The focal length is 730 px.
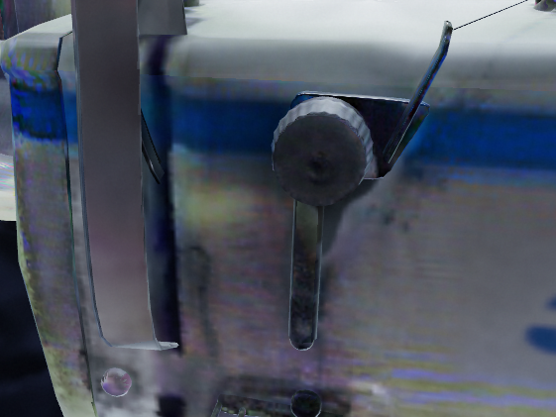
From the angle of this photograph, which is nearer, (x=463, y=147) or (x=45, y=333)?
(x=463, y=147)

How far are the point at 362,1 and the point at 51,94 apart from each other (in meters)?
0.09

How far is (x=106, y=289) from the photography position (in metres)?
0.13

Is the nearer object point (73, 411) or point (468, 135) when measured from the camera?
point (468, 135)

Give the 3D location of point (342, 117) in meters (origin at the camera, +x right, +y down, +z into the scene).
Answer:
(0.011, -0.015, 0.123)

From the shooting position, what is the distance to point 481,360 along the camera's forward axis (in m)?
0.15

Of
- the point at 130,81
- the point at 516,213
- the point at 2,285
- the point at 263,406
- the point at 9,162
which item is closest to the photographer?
the point at 130,81

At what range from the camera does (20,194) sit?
6.45 inches

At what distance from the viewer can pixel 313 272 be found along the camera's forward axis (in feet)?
0.49

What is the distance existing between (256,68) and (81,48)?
3.8 cm

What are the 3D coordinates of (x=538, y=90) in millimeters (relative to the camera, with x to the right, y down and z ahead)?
(48, -22, 140)

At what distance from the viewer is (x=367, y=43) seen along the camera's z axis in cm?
15.0

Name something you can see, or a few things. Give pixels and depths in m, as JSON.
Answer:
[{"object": "dark grey knob", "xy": [327, 172], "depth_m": 0.125}]

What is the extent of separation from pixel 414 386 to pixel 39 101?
102 millimetres

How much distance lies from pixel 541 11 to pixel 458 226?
6.2 centimetres

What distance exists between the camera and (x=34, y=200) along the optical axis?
0.16 meters

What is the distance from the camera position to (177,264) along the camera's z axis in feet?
0.53

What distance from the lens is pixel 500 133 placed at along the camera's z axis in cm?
14.3
